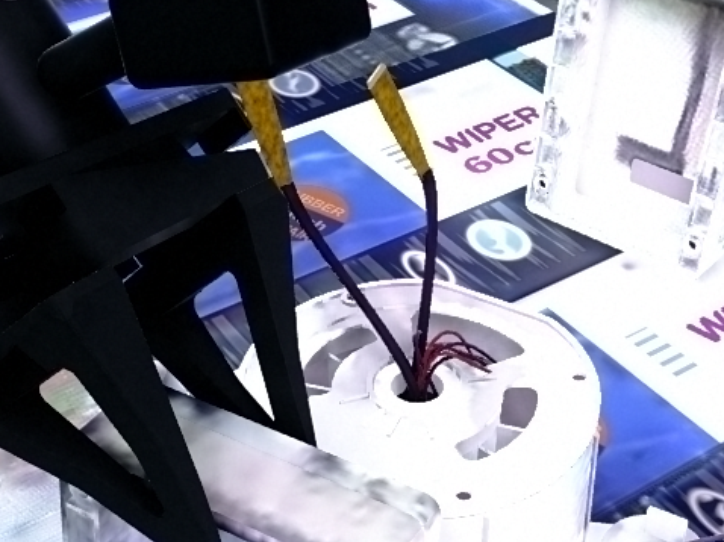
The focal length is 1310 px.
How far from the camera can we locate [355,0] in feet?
0.957

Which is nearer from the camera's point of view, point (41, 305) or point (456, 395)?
point (41, 305)

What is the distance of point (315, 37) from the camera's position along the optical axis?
28.0 cm

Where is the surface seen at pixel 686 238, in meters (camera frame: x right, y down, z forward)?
(0.156, -0.016, 0.628)

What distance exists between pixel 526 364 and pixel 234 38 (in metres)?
0.206

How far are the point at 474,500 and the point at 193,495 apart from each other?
3.94 inches

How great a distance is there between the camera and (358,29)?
0.961 feet

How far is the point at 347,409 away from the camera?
1.388 feet

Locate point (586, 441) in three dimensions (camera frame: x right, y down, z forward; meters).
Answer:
(0.070, 0.053, 0.406)

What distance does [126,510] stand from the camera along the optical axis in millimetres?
333

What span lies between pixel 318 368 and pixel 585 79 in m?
0.251

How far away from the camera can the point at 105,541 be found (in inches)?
14.51

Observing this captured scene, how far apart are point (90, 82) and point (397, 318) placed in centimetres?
17.6

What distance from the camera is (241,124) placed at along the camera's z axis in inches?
14.32

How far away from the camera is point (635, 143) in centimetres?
65.8

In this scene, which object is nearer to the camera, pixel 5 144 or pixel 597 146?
pixel 5 144

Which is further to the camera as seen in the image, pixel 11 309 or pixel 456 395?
pixel 456 395
